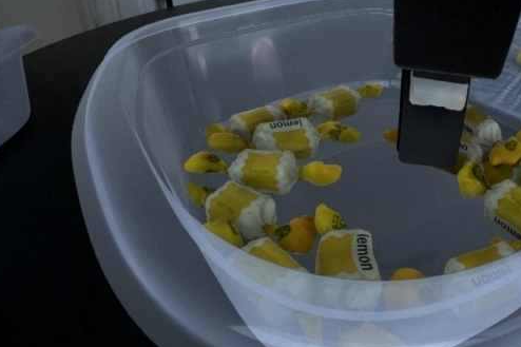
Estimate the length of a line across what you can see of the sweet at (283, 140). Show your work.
Physical span ≈ 5.8 cm
Edges: (218, 150), (357, 130)
Apparent span = √((357 − 218)² + (150 − 130)²) = 140 px
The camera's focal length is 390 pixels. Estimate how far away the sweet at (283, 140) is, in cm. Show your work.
Distance from the camera = focal length × physical span ÷ apparent span = 390 × 5.8 ÷ 140 = 16.2 cm
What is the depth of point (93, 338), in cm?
9.0
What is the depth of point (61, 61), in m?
0.318
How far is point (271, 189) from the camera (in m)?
0.132
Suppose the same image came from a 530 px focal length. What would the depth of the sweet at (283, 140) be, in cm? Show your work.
Distance from the camera = focal length × physical span ÷ apparent span = 530 × 5.8 ÷ 140 = 22.0 cm
